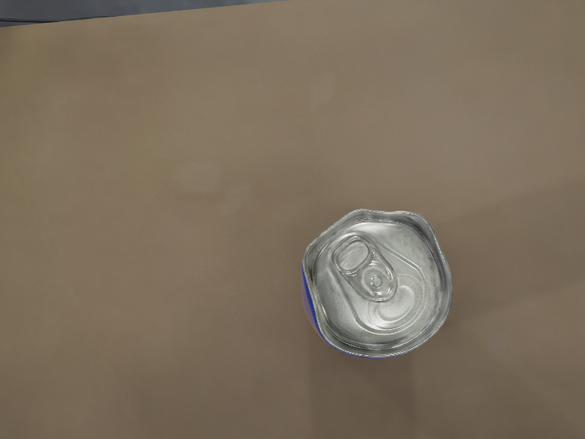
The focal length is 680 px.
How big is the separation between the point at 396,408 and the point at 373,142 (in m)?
0.141

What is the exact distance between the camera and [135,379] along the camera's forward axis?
353mm

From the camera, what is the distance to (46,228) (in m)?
0.370

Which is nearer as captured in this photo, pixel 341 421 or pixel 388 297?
pixel 388 297

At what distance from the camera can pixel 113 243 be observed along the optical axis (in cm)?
36.7

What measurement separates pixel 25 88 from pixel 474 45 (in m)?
0.253

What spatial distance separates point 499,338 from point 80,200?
235 millimetres

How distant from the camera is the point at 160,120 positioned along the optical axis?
378 millimetres

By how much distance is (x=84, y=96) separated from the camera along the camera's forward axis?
38.3 centimetres

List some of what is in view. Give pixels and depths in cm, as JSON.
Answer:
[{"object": "drink can", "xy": [357, 289], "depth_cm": 22.6}]

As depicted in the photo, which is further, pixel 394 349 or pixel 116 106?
pixel 116 106

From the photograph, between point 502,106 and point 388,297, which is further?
point 502,106

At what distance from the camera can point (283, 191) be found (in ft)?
1.206

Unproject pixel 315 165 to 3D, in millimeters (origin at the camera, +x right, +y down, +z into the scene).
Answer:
(13, -30, 369)

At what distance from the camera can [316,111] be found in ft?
1.230

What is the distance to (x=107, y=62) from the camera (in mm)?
386

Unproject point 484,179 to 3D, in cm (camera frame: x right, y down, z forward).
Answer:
(10.4, -2.2, 36.4)

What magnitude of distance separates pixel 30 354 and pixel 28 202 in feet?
0.267
